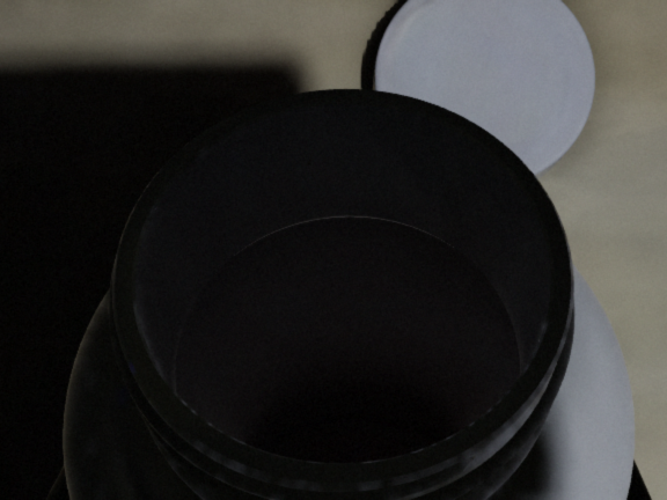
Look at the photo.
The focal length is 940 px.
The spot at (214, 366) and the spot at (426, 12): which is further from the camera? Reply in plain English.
The spot at (426, 12) is more distant.
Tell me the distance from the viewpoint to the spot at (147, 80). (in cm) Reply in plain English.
Depth: 17.9 centimetres.
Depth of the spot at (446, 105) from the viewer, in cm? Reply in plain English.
The depth is 16.5 centimetres.
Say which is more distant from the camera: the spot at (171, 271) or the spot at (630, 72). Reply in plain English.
Probably the spot at (630, 72).
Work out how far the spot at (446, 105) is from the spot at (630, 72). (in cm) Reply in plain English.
roughly 3.9 centimetres
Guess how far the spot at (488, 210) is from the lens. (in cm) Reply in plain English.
The camera is 8.1 centimetres from the spot at (488, 210).
